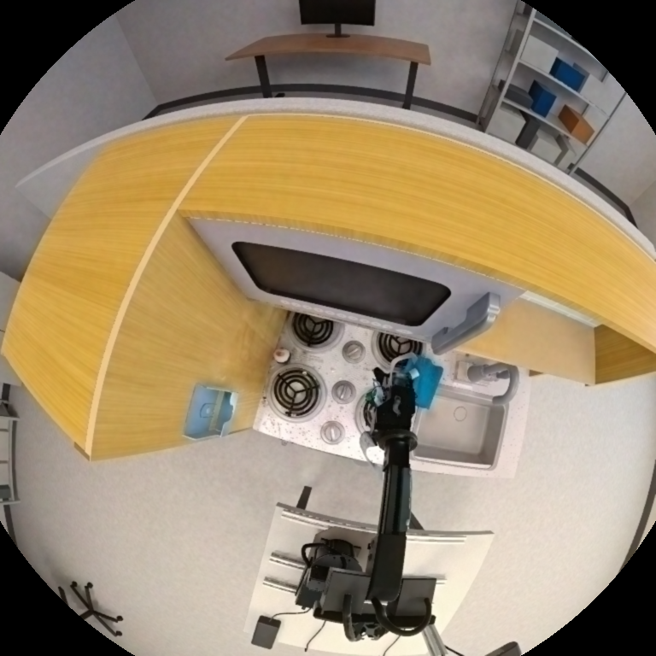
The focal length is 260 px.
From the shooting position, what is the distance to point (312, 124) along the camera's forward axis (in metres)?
0.213

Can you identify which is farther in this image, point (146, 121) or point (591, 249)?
point (146, 121)

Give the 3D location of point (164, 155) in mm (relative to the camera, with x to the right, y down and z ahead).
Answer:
(-190, -200, 216)

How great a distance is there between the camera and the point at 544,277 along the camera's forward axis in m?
0.157

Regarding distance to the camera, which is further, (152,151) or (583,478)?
(583,478)

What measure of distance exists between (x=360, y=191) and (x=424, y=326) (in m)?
0.191

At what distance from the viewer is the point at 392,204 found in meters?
0.176

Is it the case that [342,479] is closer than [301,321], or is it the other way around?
[301,321]

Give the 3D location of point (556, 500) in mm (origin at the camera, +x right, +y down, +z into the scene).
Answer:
(1379, 1044, 896)

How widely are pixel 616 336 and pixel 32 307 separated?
91.8 centimetres

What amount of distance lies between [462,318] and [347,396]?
1.188 feet

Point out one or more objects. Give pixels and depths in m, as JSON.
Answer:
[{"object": "microwave door", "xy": [261, 256], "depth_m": 0.261}, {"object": "tap spout", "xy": [514, 380], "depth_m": 0.380}]

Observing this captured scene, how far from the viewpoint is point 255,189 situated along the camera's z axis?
0.186 m

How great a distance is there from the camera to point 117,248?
18.0 centimetres

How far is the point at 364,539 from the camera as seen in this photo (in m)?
0.415

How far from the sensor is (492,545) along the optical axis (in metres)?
0.873

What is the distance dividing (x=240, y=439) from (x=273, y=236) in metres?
1.149

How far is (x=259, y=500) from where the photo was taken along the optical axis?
102.6cm
